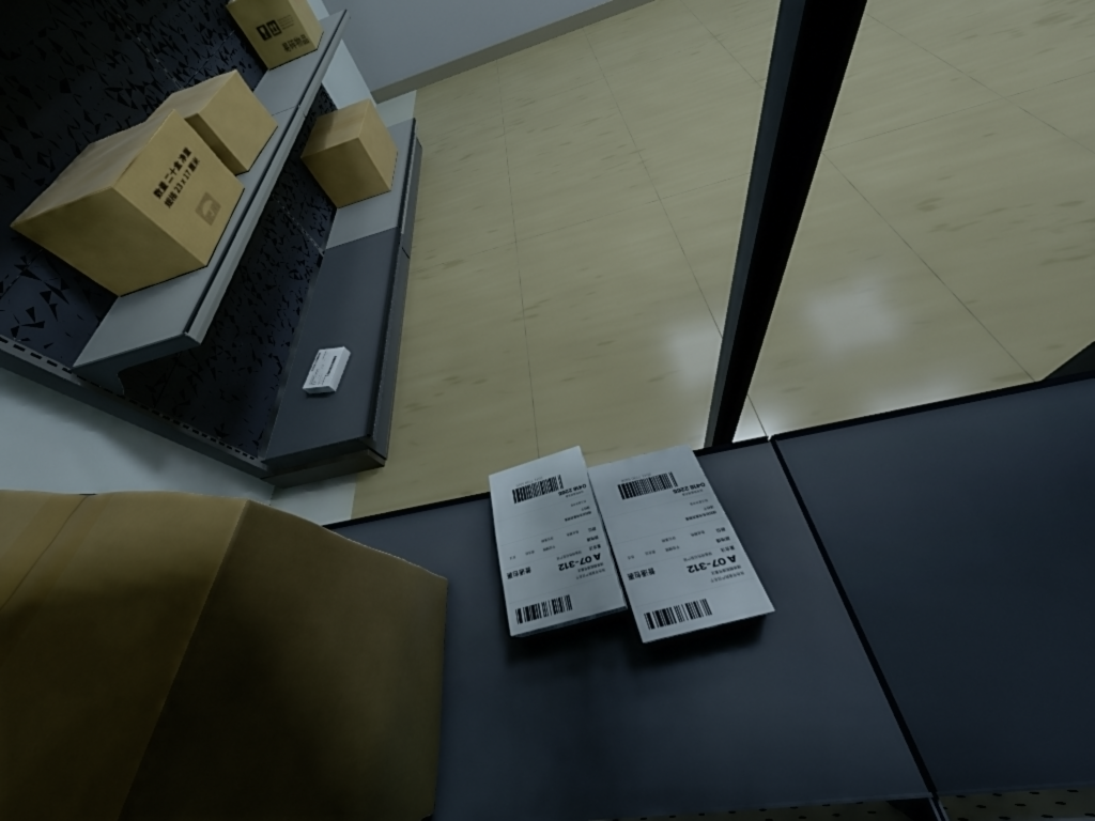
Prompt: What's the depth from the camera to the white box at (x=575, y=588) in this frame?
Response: 36.1 centimeters

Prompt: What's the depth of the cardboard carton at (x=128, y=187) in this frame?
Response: 78.2 centimeters

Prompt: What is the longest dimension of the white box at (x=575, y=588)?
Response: 15.8 centimeters

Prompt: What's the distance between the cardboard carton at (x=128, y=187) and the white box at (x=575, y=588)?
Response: 109.5 centimeters

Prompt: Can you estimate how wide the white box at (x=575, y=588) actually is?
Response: 10.4 centimeters

